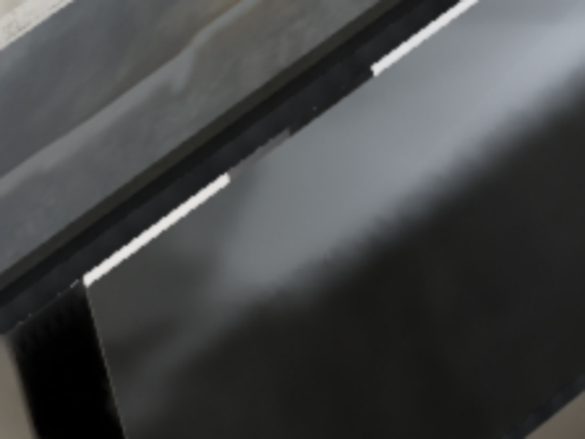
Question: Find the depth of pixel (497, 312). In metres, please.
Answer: ~4.86 meters

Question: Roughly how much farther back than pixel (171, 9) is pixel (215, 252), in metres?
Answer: ~0.83 meters

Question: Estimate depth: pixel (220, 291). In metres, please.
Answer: ~4.97 meters

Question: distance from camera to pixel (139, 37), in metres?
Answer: ~4.19 meters

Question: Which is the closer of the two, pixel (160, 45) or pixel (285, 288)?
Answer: Pixel (160, 45)

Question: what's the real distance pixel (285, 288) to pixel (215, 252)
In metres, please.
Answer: ~0.11 meters

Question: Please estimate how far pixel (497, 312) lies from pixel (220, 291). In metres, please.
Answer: ~0.31 meters

